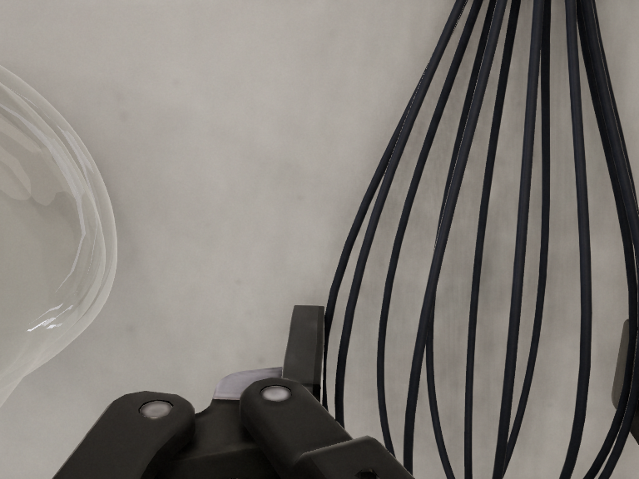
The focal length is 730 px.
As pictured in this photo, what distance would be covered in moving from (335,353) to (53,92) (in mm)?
96

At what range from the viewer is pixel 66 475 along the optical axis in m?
0.10

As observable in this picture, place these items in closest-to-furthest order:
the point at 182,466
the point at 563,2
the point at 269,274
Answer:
the point at 182,466, the point at 563,2, the point at 269,274

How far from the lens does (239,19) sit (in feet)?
0.54

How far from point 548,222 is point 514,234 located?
0.01 metres

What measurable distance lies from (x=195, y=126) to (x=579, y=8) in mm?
89

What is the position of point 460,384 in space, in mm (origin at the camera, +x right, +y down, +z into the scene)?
(38, 39, 195)

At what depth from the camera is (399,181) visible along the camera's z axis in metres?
0.18

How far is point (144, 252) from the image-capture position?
186 mm

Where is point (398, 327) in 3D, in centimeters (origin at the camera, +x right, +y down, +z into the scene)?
(2.1, 2.3, 19.0)

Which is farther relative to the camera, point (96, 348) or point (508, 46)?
point (96, 348)

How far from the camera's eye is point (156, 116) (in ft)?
0.57

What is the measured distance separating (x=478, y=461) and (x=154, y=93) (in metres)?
0.13

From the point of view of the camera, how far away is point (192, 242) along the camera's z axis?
0.606 feet

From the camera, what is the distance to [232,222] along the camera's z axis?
0.18 metres

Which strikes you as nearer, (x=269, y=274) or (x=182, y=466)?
(x=182, y=466)

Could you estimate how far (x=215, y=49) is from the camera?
168 millimetres

